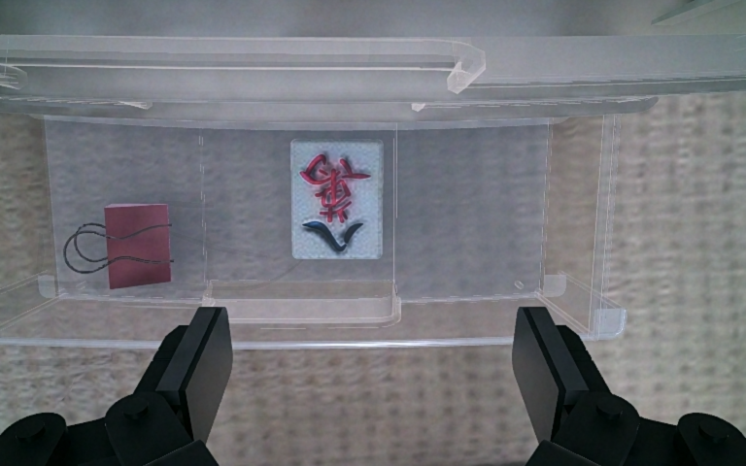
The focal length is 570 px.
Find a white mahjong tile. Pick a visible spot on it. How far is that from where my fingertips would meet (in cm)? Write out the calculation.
Where the fingertips would meet: at (372, 324), depth ≈ 16.6 cm
White mahjong tile: at (345, 200), depth ≈ 19.8 cm
Forward = object depth - fingertip depth = 19.8 - 16.6 = 3.2 cm
Right of the fingertips ≈ -0.9 cm
Down from the fingertips ≈ -3.8 cm
Total distance = √(forward² + right² + down²) = √(3.2² + (-0.9)² + (-3.8)²) = 5.0 cm
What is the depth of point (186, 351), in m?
0.136
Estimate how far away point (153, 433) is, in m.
0.111
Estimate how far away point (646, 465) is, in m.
0.112
